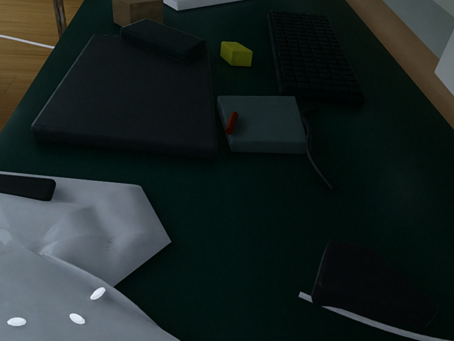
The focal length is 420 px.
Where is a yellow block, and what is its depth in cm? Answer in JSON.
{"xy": [244, 56], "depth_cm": 68.6}
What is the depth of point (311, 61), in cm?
68.4
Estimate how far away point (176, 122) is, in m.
0.515
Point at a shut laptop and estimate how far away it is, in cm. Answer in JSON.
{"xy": [151, 104], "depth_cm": 54.4}
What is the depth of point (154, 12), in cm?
78.1
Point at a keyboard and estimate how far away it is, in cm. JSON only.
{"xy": [299, 65], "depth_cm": 67.0}
